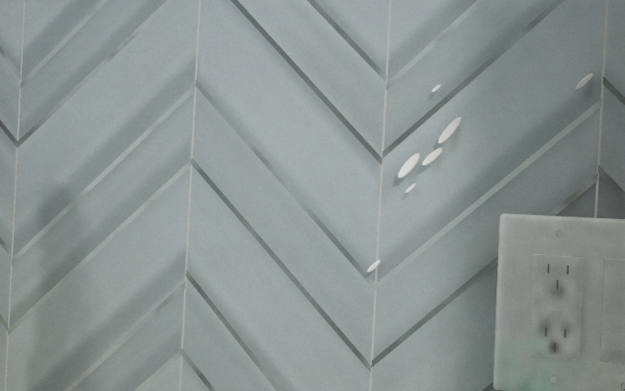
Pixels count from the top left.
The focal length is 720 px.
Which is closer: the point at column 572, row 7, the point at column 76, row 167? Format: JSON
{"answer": "point at column 572, row 7"}
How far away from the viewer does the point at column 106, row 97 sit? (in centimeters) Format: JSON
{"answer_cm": 56.9}
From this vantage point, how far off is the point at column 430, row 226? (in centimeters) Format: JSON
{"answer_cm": 51.2}
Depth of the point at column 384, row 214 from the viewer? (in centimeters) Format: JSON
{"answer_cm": 51.9}
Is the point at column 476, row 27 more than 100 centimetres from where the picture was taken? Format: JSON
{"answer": false}
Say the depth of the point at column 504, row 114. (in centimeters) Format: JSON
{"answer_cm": 50.1}
